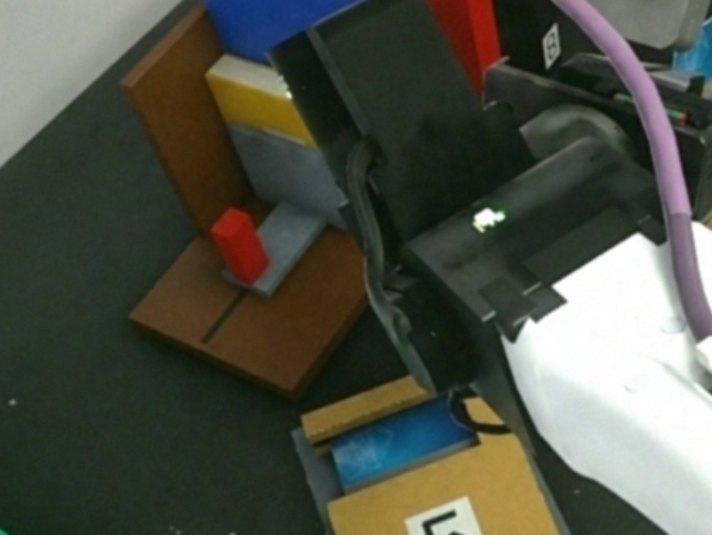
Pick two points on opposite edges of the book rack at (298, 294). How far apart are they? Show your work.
True span ≈ 20.3 cm
Edge pixels: (137, 121), (323, 366)
Apparent span = √((323 − 137)² + (366 − 121)²) = 308 px
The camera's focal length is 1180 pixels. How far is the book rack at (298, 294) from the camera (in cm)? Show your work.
Depth = focal length × true span / apparent span = 1180 × 20.3 / 308 = 77.8 cm
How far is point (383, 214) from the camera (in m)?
0.40
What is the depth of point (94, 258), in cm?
89.0
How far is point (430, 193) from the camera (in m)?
0.38
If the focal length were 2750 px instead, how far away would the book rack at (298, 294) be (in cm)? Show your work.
Depth = focal length × true span / apparent span = 2750 × 20.3 / 308 = 181.2 cm
